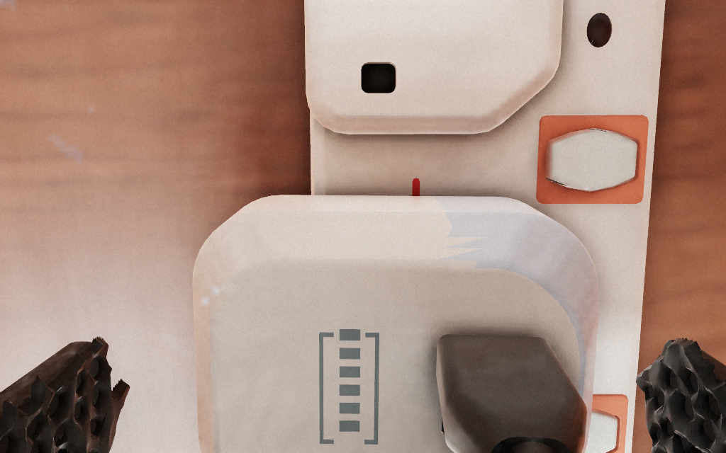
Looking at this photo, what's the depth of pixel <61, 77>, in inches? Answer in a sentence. The depth of pixel <61, 77> is 5.7 in.
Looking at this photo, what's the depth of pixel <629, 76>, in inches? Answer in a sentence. The depth of pixel <629, 76> is 4.7 in.
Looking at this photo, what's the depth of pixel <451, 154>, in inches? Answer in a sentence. The depth of pixel <451, 154> is 4.8 in.
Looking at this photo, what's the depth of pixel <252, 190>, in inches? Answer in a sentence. The depth of pixel <252, 190> is 5.9 in.
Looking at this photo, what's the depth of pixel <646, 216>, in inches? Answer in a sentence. The depth of pixel <646, 216> is 4.9 in.
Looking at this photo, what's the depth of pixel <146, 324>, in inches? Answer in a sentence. The depth of pixel <146, 324> is 6.1 in.
